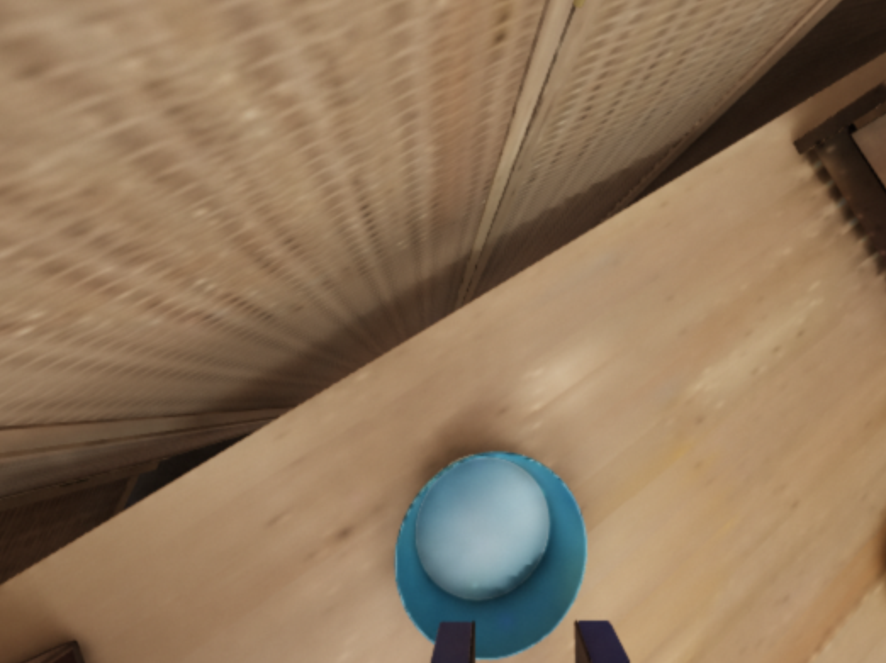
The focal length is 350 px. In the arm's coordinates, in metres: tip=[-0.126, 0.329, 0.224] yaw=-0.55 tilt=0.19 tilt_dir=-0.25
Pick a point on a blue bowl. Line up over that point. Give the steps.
Blue bowl: at (467, 568)
Spot straight below the gripper: (473, 515)
Error right in the picture ≈ -0.004 m
Error up in the picture ≈ -0.036 m
Picture right, in the arm's axes = (cos(yaw), sin(yaw)) = (cos(-0.55), sin(-0.55)) = (0.853, -0.523)
Picture up, in the arm's axes = (-sin(yaw), cos(yaw)) = (0.523, 0.853)
Move = error right × picture right + error up × picture up = -0.004 × (0.853, -0.523) + (-0.036) × (0.523, 0.853) = (-0.022, -0.029) m
Goal = tip + move = (-0.126, 0.329) + (-0.022, -0.029) = (-0.148, 0.300) m
Length of the move = √((-0.022)² + (-0.029)²) = 0.036 m
Lined up to begin with (within 0.02 m)? 0.036 ≥ 0.02, so no
